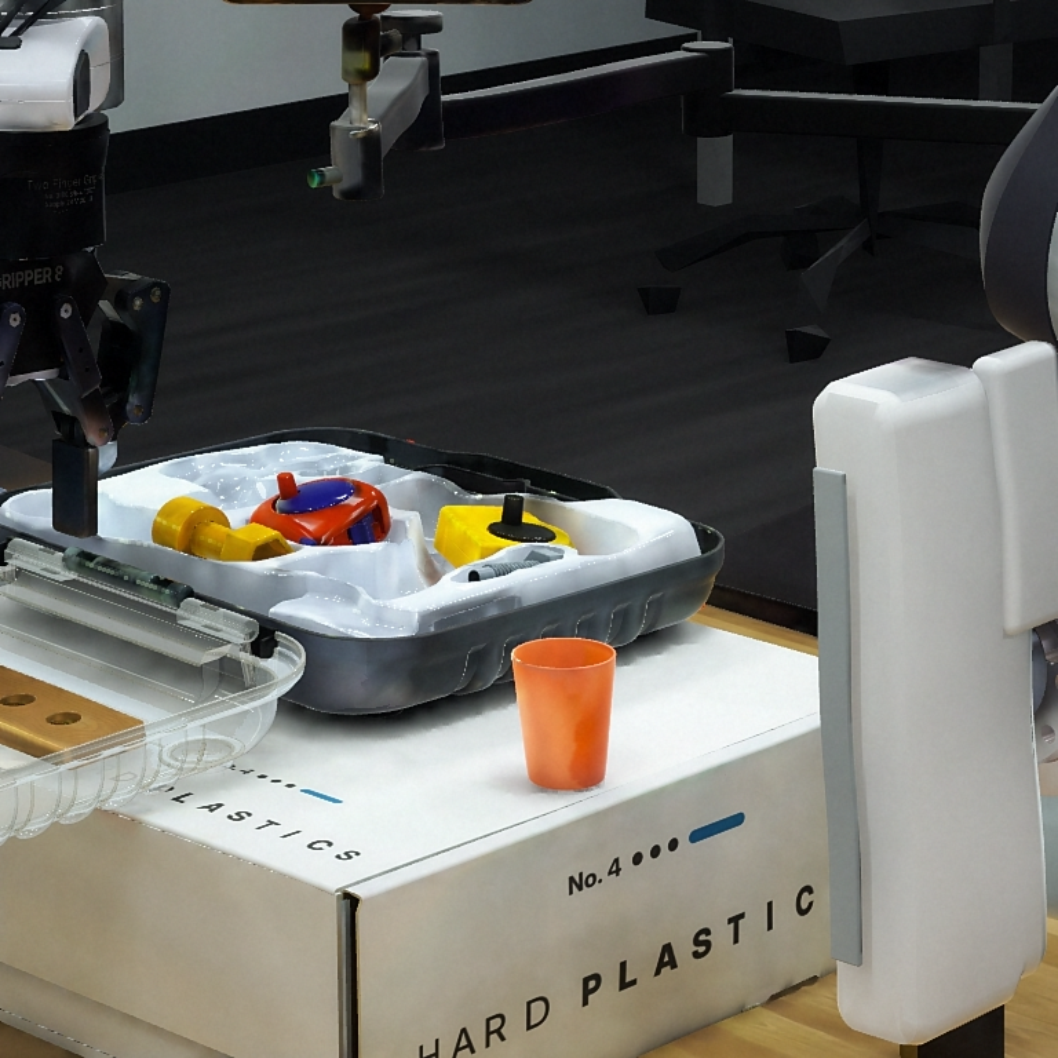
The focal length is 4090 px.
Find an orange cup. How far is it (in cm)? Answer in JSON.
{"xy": [561, 726], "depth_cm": 157.6}
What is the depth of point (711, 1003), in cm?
164.5
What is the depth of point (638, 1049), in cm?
161.8
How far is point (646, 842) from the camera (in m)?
1.594
